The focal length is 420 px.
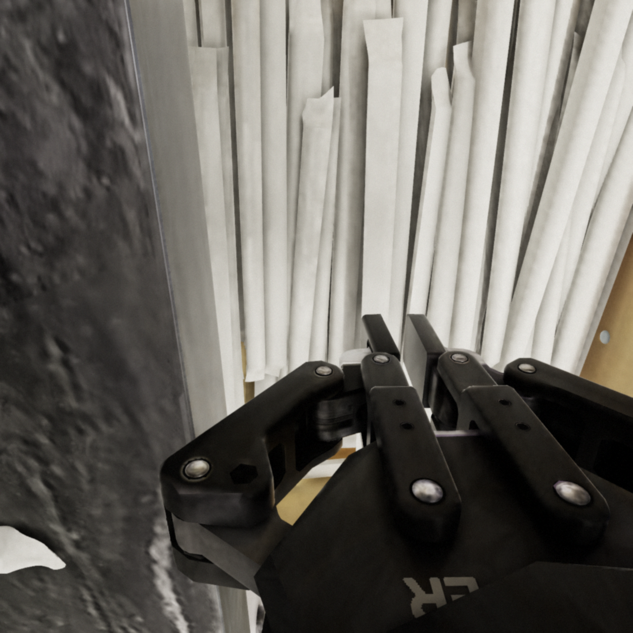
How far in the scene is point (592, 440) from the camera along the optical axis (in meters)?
0.108

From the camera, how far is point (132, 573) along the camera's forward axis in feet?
0.481

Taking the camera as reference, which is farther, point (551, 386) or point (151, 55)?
point (551, 386)

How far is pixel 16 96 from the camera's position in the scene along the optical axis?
8.3cm

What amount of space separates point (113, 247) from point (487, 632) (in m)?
0.096

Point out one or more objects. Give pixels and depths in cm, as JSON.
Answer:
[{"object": "wrapped straw", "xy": [474, 227], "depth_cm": 20.5}]

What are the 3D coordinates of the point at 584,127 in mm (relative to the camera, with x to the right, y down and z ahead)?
(117, -83, 183)

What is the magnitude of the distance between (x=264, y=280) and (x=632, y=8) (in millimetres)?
192

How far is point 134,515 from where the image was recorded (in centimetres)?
13.4

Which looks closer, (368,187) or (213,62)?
(213,62)

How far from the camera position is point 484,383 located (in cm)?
11.5

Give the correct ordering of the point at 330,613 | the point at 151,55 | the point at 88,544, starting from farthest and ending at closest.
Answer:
the point at 88,544
the point at 151,55
the point at 330,613

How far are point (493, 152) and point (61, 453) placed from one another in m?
0.205

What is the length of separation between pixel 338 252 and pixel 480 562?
6.89 inches

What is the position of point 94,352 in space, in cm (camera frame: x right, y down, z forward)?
(-5.7, 0.9, 10.8)

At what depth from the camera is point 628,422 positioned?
0.100 m

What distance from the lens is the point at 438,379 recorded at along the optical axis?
13.0 cm

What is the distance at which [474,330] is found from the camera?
25.1 centimetres
